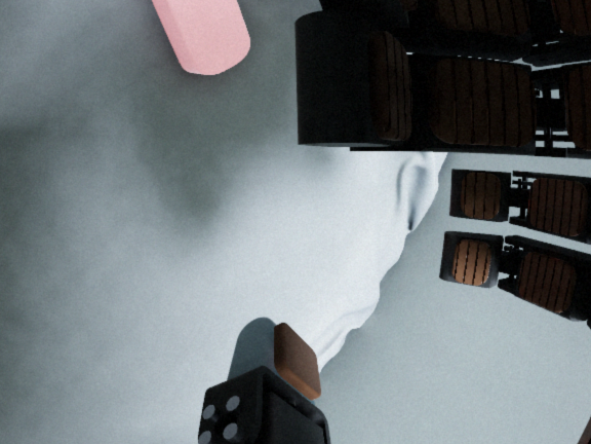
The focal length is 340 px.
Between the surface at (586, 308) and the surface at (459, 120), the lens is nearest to the surface at (459, 120).
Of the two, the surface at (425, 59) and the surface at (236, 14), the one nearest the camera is the surface at (425, 59).
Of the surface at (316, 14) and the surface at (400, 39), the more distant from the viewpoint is the surface at (400, 39).
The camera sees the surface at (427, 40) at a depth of 6.1 cm.
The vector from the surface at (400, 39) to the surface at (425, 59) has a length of 0.7 cm.
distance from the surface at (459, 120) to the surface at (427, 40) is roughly 1.9 cm
